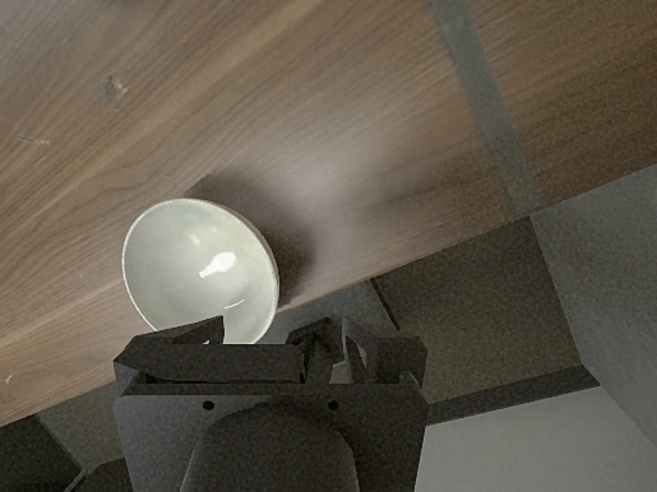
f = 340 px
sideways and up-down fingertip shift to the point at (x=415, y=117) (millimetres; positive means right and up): +100, +124
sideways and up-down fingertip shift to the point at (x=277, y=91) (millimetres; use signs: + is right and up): -7, +146
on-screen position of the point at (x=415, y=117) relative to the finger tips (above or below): above
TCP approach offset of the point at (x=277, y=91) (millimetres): 127
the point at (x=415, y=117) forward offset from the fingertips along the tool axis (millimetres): 102
